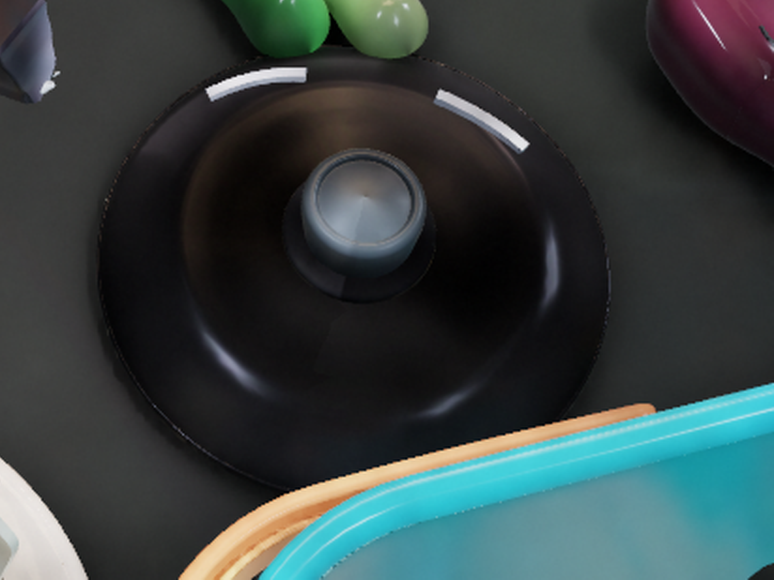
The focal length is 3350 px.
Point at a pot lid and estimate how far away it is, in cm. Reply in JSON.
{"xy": [320, 344], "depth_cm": 71.5}
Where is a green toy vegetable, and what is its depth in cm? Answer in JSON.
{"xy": [297, 6], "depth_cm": 76.1}
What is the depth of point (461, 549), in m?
0.584
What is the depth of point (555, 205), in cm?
73.9
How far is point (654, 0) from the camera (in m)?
0.757
